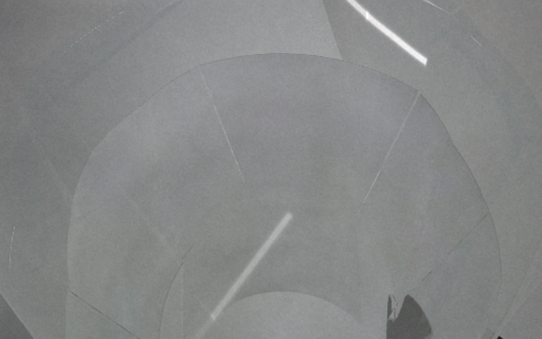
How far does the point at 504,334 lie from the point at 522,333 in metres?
0.01

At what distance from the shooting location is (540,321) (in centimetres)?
36.8

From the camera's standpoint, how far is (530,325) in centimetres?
37.3

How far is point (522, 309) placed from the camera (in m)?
0.37

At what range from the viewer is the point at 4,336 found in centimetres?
19.1

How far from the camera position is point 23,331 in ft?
0.64

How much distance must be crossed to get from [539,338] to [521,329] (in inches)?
0.48

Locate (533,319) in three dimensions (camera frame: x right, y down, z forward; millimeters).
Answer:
(181, 103, 371)

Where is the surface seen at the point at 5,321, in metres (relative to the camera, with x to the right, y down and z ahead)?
(-0.095, 0.054, 0.192)

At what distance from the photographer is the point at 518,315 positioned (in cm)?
37.7

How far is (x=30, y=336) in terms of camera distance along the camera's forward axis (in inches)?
7.76

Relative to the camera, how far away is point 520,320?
0.38 m

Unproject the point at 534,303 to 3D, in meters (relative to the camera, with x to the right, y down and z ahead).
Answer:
(0.180, 0.092, 0.368)

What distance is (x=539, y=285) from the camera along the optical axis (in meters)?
0.36
